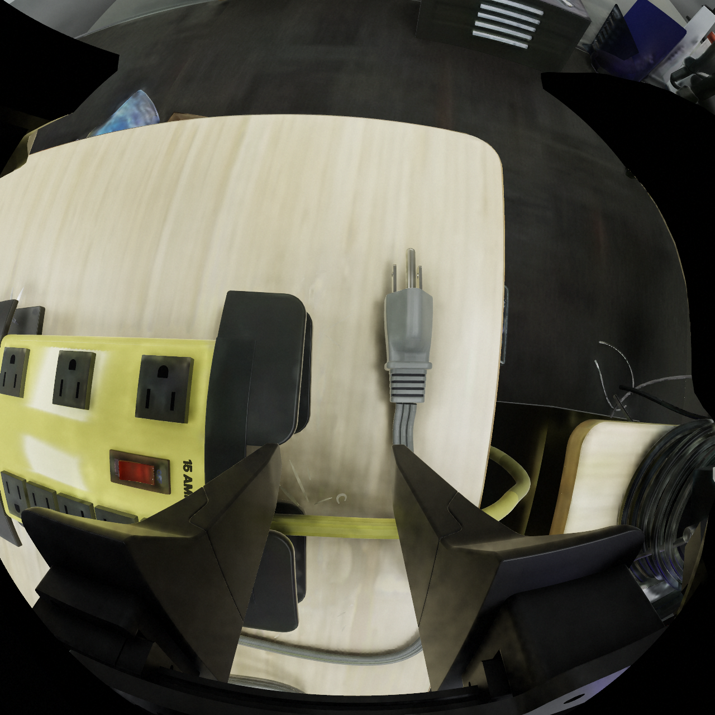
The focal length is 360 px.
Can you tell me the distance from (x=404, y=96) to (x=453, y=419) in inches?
53.08

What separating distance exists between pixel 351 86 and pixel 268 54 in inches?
17.56

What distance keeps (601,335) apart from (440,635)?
4.081 ft

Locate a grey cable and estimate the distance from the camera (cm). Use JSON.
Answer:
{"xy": [271, 648], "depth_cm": 15.7}

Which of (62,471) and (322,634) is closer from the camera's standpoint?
(62,471)

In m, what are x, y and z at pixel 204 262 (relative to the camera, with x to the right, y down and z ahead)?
(-0.085, -0.052, 0.180)

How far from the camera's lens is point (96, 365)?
0.450 feet

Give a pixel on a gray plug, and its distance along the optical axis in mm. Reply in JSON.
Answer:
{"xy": [411, 371], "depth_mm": 161}

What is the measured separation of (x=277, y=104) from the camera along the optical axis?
1.07m

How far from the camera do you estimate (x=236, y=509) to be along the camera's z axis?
75 millimetres

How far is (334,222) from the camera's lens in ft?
0.60

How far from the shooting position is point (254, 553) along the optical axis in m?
0.08

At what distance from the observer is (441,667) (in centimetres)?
5.4

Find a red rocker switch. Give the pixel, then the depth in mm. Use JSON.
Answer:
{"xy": [125, 468], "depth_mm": 126}

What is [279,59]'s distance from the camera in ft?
3.58

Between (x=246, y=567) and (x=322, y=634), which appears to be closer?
(x=246, y=567)

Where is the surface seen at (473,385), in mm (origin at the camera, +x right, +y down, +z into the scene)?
(59, 14, 175)

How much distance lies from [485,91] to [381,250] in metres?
1.43

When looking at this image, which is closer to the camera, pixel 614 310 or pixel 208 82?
pixel 614 310

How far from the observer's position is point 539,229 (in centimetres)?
102.8
